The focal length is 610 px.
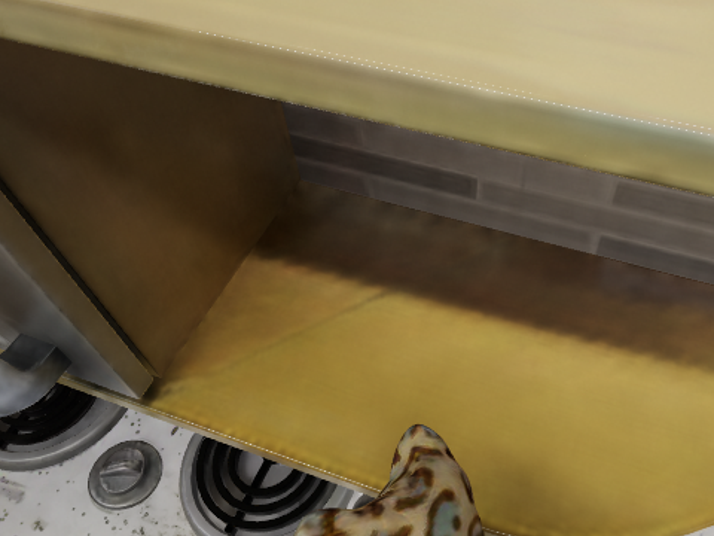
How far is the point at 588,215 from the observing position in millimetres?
254

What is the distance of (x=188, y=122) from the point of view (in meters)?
0.23

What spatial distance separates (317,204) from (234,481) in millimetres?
252

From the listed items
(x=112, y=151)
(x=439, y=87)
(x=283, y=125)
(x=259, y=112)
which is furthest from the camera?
(x=283, y=125)

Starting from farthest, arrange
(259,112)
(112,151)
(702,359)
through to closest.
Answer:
(259,112), (702,359), (112,151)

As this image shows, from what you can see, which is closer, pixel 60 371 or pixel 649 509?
pixel 649 509

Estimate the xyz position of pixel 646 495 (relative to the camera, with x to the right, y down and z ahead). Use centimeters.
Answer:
(10.2, 8.0, 20.3)

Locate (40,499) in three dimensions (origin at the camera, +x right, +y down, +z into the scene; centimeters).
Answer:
(-23.3, 17.2, 49.0)

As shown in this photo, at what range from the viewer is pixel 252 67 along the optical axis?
8.2 cm

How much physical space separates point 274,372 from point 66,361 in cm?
7.4

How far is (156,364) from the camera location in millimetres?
251

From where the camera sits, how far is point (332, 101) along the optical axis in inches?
3.19

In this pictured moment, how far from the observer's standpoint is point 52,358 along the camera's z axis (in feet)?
0.76

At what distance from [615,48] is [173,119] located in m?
0.18

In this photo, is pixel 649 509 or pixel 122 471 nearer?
pixel 649 509

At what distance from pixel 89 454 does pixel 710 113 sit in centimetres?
53.2

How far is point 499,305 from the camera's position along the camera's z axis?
0.26 metres

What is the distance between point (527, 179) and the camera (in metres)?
0.25

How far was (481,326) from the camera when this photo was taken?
0.829 ft

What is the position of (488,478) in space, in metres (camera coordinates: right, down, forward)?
(0.047, 0.075, 0.214)

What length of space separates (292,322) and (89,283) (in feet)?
0.28

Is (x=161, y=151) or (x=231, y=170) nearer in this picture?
(x=161, y=151)
